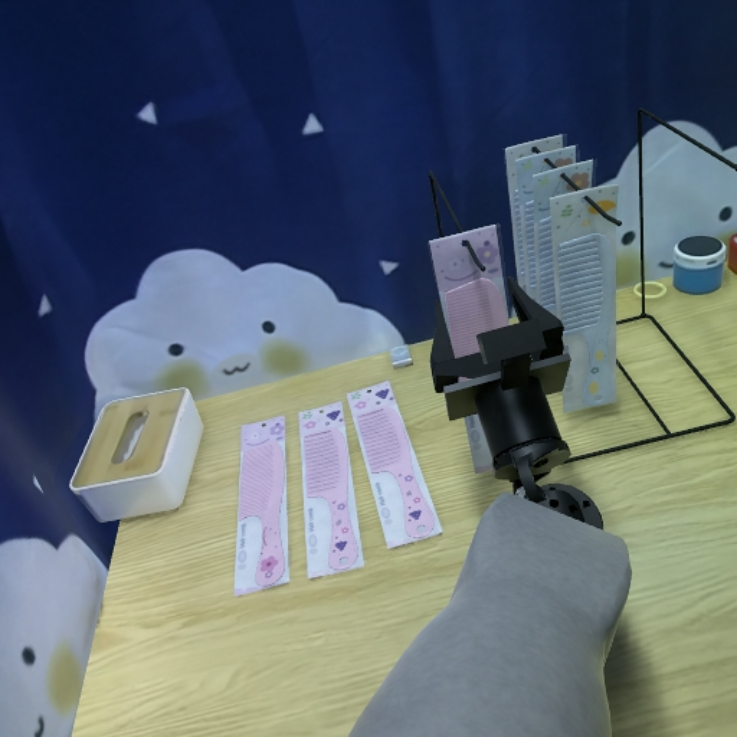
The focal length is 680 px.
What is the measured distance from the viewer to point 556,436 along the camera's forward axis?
20.58 inches

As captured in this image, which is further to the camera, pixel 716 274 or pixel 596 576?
pixel 716 274

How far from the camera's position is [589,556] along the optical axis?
390mm

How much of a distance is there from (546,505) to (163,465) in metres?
0.462

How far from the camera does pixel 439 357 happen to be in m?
0.550

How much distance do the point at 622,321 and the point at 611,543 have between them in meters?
0.516

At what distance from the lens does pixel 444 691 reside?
25.4 centimetres

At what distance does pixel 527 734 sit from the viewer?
23.9 centimetres

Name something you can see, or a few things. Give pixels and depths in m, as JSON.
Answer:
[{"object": "white tissue box", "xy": [148, 498], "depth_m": 0.787}, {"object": "small blue speaker", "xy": [690, 272], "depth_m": 0.874}, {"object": "pink comb", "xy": [386, 432], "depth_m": 0.814}]

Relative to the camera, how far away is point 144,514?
80.5cm

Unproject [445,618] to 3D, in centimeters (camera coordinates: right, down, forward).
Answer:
(3.6, 11.8, 31.9)

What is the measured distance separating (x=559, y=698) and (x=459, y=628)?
5.2cm

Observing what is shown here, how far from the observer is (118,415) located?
873 millimetres

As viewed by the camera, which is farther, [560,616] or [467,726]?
[560,616]

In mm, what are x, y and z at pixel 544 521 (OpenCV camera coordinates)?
(110, 96, 423)

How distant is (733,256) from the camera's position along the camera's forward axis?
897 mm

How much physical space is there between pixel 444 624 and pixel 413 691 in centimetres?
5.6

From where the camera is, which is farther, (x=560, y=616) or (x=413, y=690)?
(x=560, y=616)
